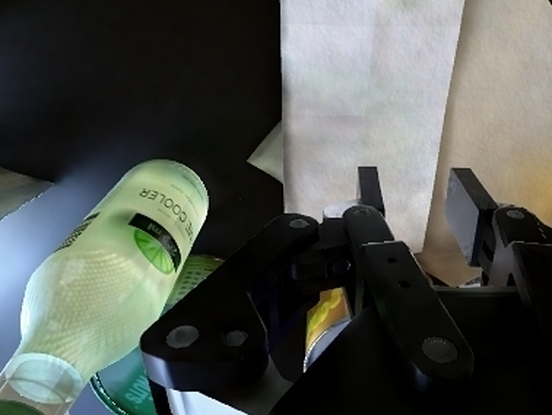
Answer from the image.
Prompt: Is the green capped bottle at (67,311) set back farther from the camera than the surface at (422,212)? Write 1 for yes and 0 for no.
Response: 0

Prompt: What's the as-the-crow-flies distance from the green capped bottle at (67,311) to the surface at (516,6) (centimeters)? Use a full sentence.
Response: The straight-line distance between the green capped bottle at (67,311) and the surface at (516,6) is 22.7 centimeters.

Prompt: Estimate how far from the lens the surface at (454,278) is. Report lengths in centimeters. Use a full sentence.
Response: The surface at (454,278) lies at roughly 27.1 centimeters from the camera.

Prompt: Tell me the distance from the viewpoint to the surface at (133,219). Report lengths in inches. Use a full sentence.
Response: Measured from the camera, the surface at (133,219) is 7.6 inches away.

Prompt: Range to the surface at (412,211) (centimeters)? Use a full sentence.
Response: Looking through the camera, the surface at (412,211) is about 24.4 centimeters away.

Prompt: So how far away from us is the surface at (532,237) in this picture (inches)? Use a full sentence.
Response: The depth of the surface at (532,237) is 4.2 inches.

